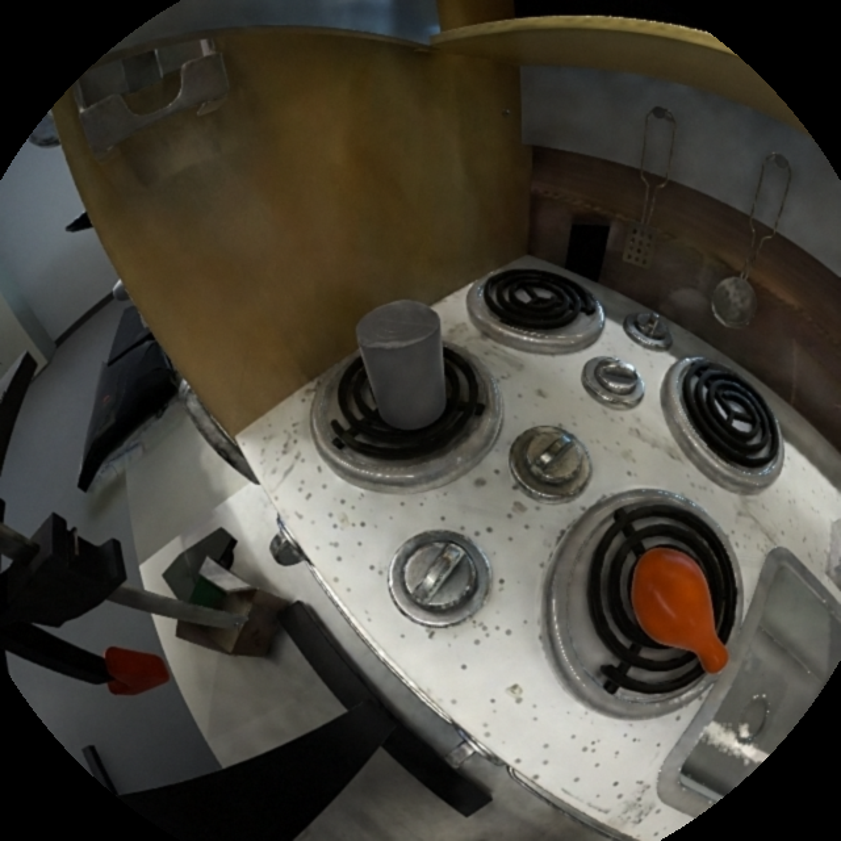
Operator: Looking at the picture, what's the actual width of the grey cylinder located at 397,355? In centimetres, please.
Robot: 4.0
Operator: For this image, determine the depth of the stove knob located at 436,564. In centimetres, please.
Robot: 14.4
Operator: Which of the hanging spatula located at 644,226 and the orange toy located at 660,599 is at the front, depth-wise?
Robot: orange toy
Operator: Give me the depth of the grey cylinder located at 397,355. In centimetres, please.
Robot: 15.2
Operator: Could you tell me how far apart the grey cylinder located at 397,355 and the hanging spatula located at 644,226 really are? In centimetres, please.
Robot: 23.5
